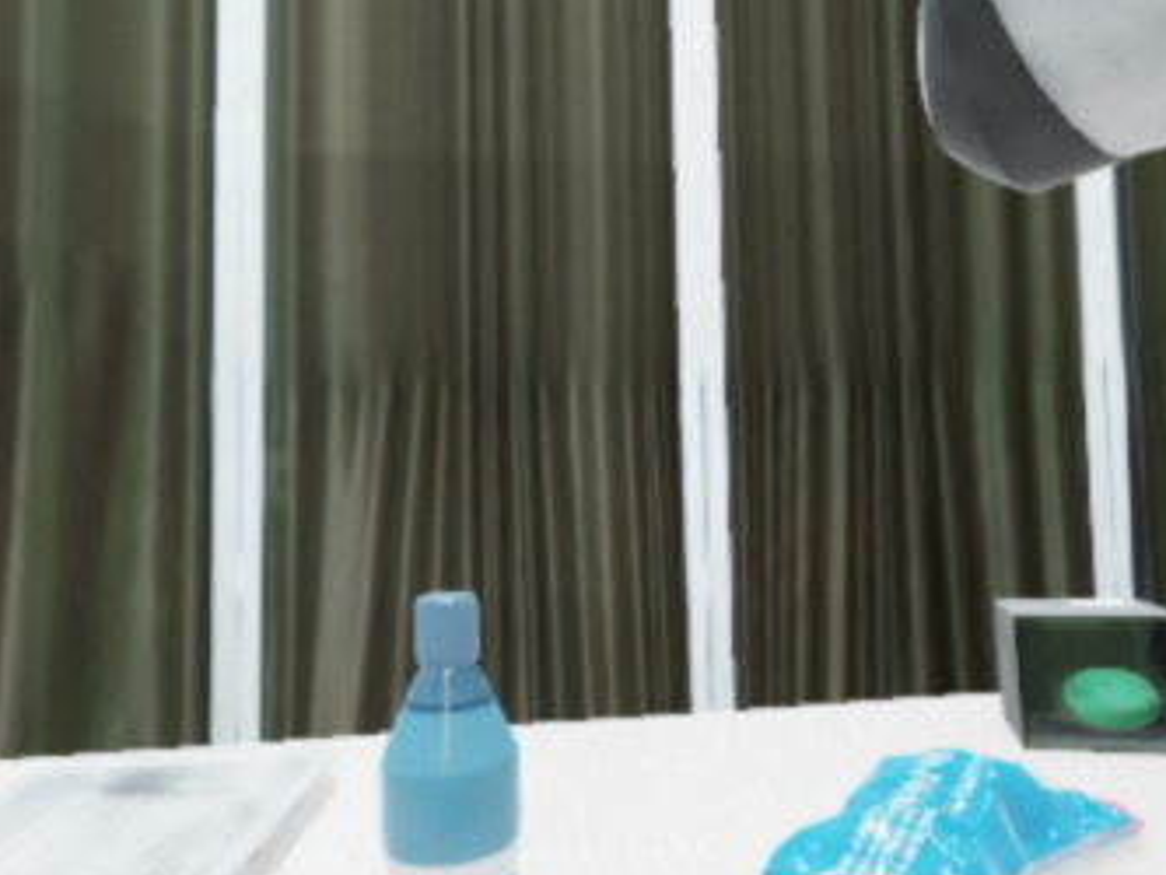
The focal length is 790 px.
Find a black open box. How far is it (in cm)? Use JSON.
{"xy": [1038, 638], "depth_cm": 61.9}
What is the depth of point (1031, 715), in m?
0.60
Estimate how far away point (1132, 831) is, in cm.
40.0
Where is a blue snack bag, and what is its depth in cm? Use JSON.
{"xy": [936, 824], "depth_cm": 34.3}
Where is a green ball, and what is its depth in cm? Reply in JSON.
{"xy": [1108, 708], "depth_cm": 55.2}
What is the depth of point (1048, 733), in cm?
56.3
